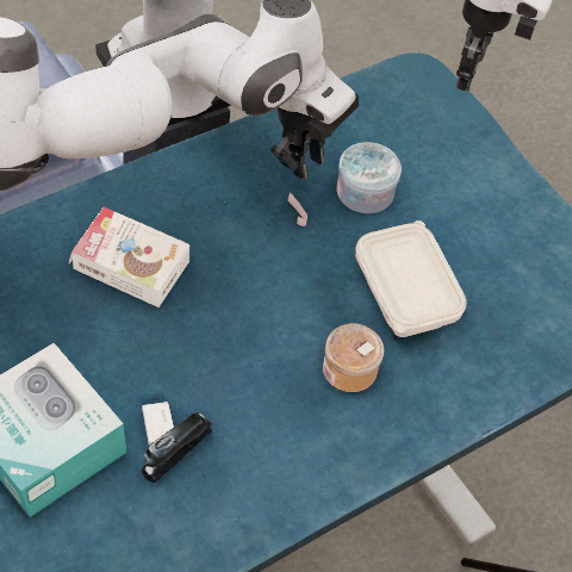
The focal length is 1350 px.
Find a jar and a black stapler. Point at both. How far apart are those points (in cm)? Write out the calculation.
Jar: at (336, 380), depth: about 198.4 cm
Black stapler: at (178, 445), depth: about 186.3 cm
Difference in the image plane: about 23.5 cm
Depth difference = 198.4 - 186.3 = 12.1 cm
Total distance = sqrt(difference in the image plane^2 + depth difference^2) = sqrt(23.5^2 + 12.1^2) = 26.4 cm
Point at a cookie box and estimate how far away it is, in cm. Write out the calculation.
Location: (137, 268)
Edge pixels: (83, 235), (178, 278)
Size in the image = sqrt((178 - 83)^2 + (278 - 235)^2) = 104 px
Actual size: about 15.9 cm
Depth = focal length * actual size / size in the image = 1350 * 15.9 / 104 = 206.4 cm
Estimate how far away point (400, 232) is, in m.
2.110
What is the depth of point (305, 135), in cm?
207.0
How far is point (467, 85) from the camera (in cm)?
211.4
